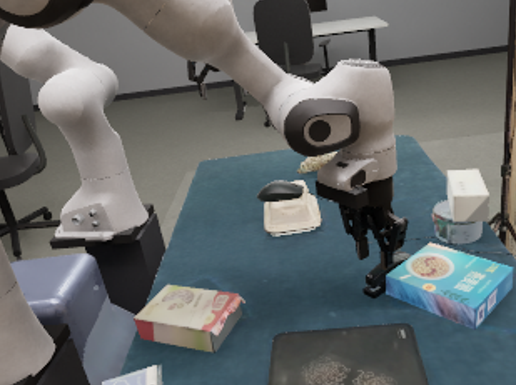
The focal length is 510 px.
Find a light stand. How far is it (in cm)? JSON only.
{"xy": [501, 224], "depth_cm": 189.2}
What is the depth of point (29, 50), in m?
1.078
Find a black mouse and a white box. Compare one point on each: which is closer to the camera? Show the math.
Black mouse: at (294, 189), depth ~ 117.4 cm
White box: at (465, 189), depth ~ 101.0 cm
Depths: 101.0 < 117.4
Answer: white box
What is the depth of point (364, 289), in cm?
92.0
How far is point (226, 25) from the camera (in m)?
0.670
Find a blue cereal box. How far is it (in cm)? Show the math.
Position in the image: (468, 285)
Edge pixels: (402, 262), (500, 301)
Apparent size = sqrt((500 - 402)**2 + (301 - 262)**2) = 105 px
Physical size ~ 17.4 cm
Depth = focal length * physical size / apparent size = 510 * 17.4 / 105 = 84.5 cm
